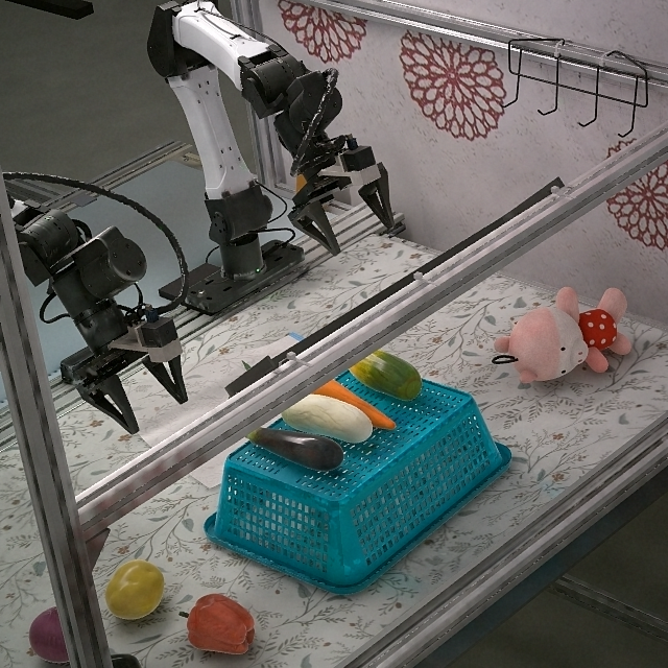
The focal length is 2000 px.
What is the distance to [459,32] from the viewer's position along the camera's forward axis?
9.706ft

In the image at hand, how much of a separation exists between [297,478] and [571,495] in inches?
14.27

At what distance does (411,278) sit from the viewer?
7.621ft

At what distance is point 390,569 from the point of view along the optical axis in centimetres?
244.2

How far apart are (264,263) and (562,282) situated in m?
0.46

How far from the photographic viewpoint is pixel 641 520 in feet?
12.29

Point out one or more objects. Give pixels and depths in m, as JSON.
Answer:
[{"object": "red bell pepper", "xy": [212, 623], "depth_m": 2.308}, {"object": "pink plush toy", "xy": [559, 342], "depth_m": 2.719}, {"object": "blue plastic basket", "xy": [347, 581], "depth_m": 2.413}, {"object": "dark purple eggplant", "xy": [314, 446], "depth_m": 2.428}, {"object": "yellow potato", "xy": [140, 590], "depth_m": 2.389}, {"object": "white vegetable", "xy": [320, 408], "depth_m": 2.490}]

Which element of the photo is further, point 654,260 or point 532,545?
point 654,260

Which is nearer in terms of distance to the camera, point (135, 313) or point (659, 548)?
point (135, 313)

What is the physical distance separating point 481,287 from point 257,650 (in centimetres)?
87.3

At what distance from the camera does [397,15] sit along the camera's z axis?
3024mm

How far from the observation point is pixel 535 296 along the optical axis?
2.98m

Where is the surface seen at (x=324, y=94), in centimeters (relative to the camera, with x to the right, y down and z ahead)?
(-1.3, -31.3, 261.6)

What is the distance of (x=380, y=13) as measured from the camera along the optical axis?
306.2 centimetres

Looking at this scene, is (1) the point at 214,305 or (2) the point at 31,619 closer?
(2) the point at 31,619

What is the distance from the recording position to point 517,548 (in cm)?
246.8

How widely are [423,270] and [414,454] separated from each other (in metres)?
0.26

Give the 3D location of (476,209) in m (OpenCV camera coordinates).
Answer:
(0.224, -0.196, 3.145)
